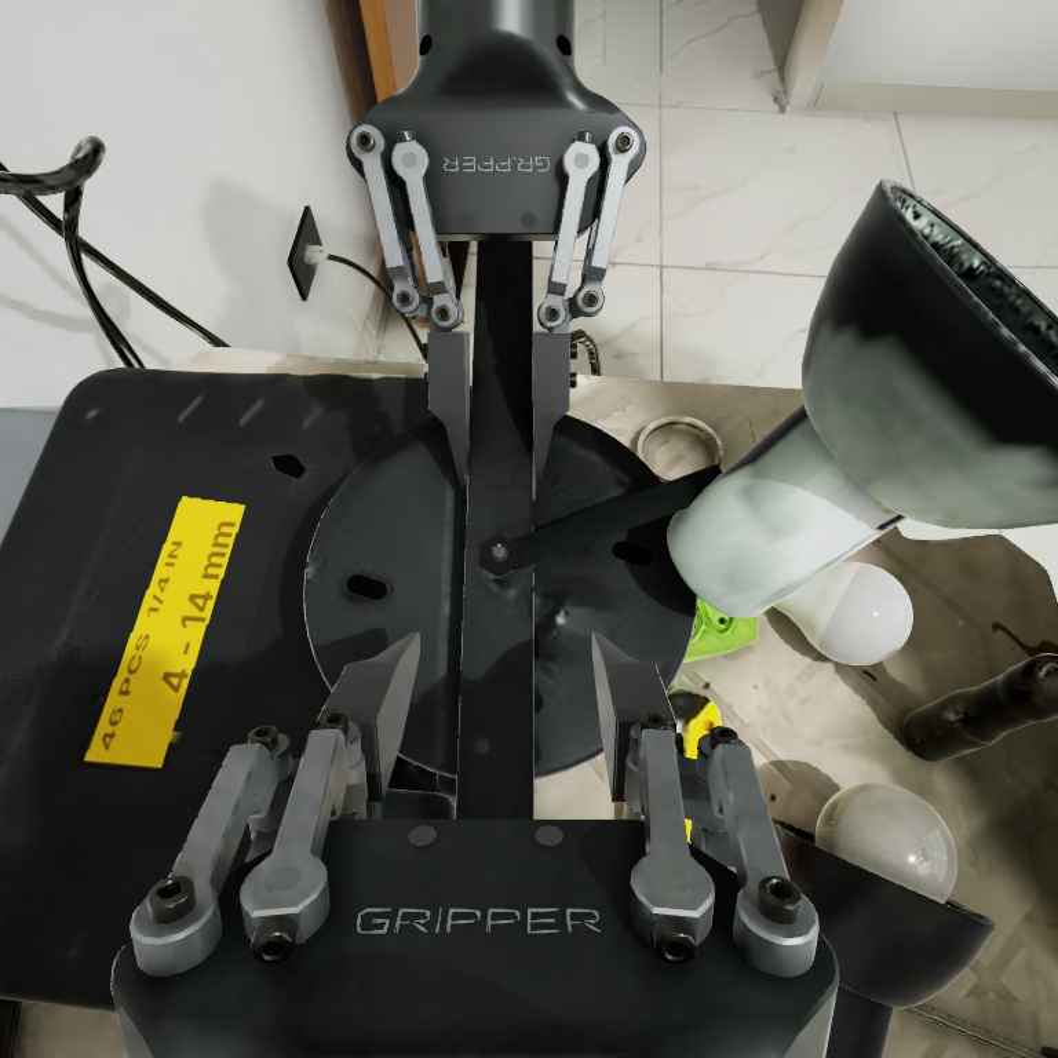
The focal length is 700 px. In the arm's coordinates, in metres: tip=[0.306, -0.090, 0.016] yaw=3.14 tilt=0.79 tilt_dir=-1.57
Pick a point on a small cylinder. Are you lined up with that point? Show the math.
Small cylinder: pixel (1035, 689)
Spot straight below the gripper: (507, 659)
Gap right in the image ≈ 0.222 m
Gap up in the image ≈ 0.009 m, ignoring height (the point only appears below the landing spot because of the viewpoint)
Image right, in the arm's axes = (cos(yaw), sin(yaw)) = (cos(3.14), sin(3.14)) = (-1.000, 0.002)
Image up, in the arm's axes = (-sin(yaw), cos(yaw)) = (-0.002, -1.000)
Move = gap right × image right + gap up × image up = 0.222 × (-1.000, 0.002) + 0.009 × (-0.002, -1.000) = (-0.222, -0.009) m
Goal = tip + move = (0.306, -0.090) + (-0.222, -0.009) = (0.084, -0.099) m
Distance to move = √((-0.222)² + (-0.009)²) = 0.222 m
Lined up (within 0.02 m)? 0.222 ≥ 0.02, so no
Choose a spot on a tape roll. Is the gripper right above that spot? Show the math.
Tape roll: pixel (656, 424)
Spot straight below the gripper: (507, 659)
Gap right in the image ≈ 0.096 m
Gap up in the image ≈ 0.219 m
Image right, in the arm's axes = (cos(yaw), sin(yaw)) = (cos(3.14), sin(3.14)) = (-1.000, 0.002)
Image up, in the arm's axes = (-sin(yaw), cos(yaw)) = (-0.002, -1.000)
Move = gap right × image right + gap up × image up = 0.096 × (-1.000, 0.002) + 0.219 × (-0.002, -1.000) = (-0.096, -0.219) m
Goal = tip + move = (0.306, -0.090) + (-0.096, -0.219) = (0.210, -0.309) m
Distance to move = √((-0.096)² + (-0.219)²) = 0.239 m
Lined up (within 0.02 m)? 0.239 ≥ 0.02, so no
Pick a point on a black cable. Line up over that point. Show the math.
Black cable: pixel (65, 182)
Spot straight below the gripper: (507, 659)
Gap right in the image ≈ -0.231 m
Gap up in the image ≈ 0.260 m
Image right, in the arm's axes = (cos(yaw), sin(yaw)) = (cos(3.14), sin(3.14)) = (-1.000, 0.002)
Image up, in the arm's axes = (-sin(yaw), cos(yaw)) = (-0.002, -1.000)
Move = gap right × image right + gap up × image up = -0.231 × (-1.000, 0.002) + 0.260 × (-0.002, -1.000) = (0.230, -0.260) m
Goal = tip + move = (0.306, -0.090) + (0.230, -0.260) = (0.536, -0.350) m
Distance to move = √(0.230² + (-0.260)²) = 0.347 m
Already lined up (within 0.02 m)? 0.347 ≥ 0.02, so no
